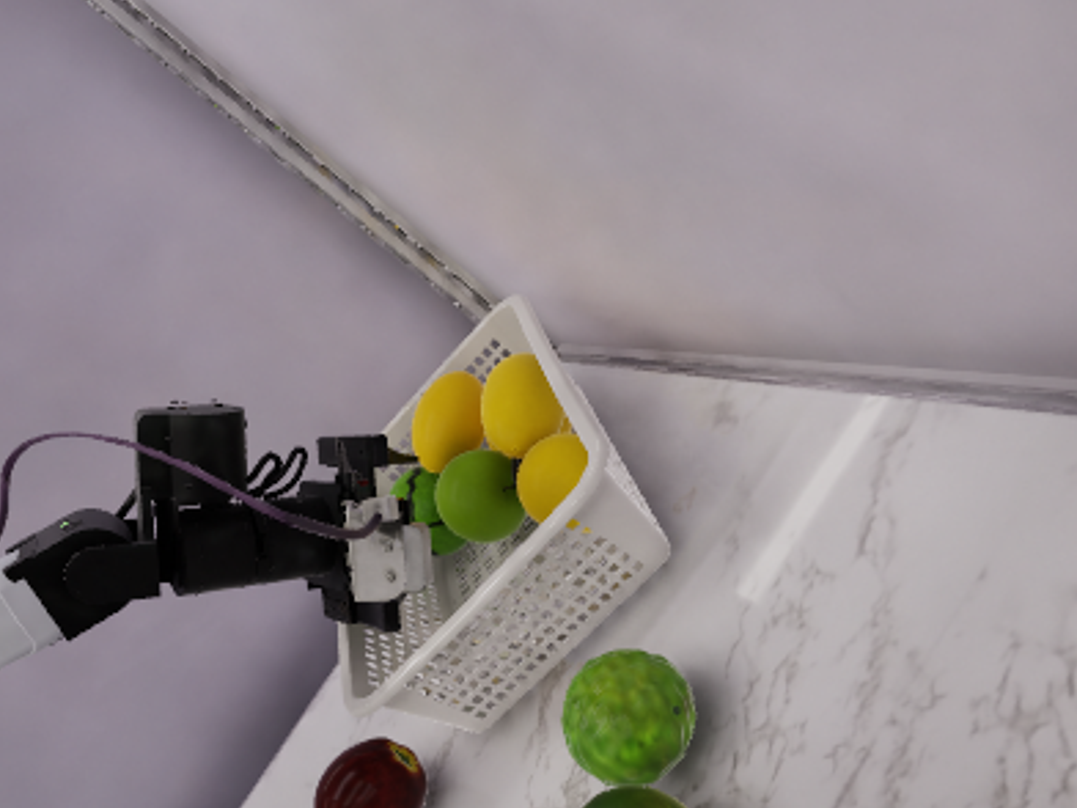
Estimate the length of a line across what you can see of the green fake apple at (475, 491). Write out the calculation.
Physical size ≈ 7.7 cm
Opposite edges: (464, 453), (492, 544)
Size in pixels = sqrt((492 - 464)^2 + (544 - 453)^2) = 95 px
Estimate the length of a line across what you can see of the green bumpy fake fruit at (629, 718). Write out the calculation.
Physical size ≈ 7.2 cm
Opposite edges: (561, 718), (694, 718)
Size in pixels = 694 - 561 = 133 px
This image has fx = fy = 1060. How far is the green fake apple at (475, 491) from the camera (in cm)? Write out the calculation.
Depth = focal length * physical size / size in pixels = 1060 * 7.7 / 95 = 85.9 cm
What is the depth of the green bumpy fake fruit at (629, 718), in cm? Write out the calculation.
Depth = focal length * physical size / size in pixels = 1060 * 7.2 / 133 = 57.4 cm
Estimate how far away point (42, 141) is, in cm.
92.3
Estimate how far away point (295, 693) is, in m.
1.094
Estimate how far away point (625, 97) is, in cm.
56.4
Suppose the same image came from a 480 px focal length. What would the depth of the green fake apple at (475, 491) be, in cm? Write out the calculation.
Depth = focal length * physical size / size in pixels = 480 * 7.7 / 95 = 38.9 cm
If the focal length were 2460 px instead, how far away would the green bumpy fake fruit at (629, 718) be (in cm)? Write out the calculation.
Depth = focal length * physical size / size in pixels = 2460 * 7.2 / 133 = 133.2 cm
